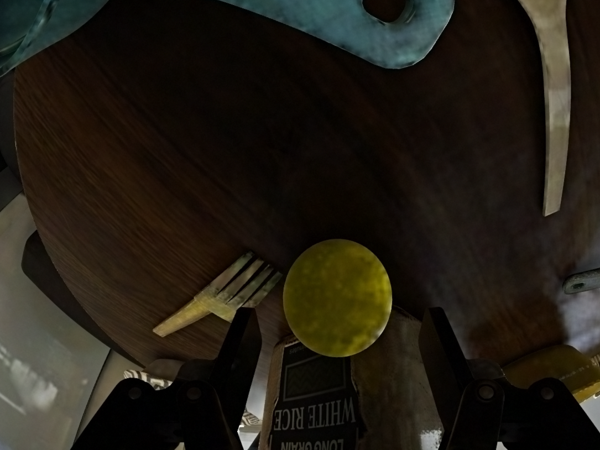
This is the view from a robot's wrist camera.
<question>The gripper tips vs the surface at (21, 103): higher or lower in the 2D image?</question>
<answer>lower</answer>
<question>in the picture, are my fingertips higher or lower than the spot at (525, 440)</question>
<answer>higher</answer>
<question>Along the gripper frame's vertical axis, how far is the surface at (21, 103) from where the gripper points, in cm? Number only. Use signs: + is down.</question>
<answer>-9.9</answer>
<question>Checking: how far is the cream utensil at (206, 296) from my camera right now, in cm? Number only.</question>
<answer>13.5</answer>
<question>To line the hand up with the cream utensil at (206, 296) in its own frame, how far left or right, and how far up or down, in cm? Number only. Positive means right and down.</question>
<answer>-6.9, 1.1</answer>
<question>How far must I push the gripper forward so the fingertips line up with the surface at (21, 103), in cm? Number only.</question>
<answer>0.6</answer>
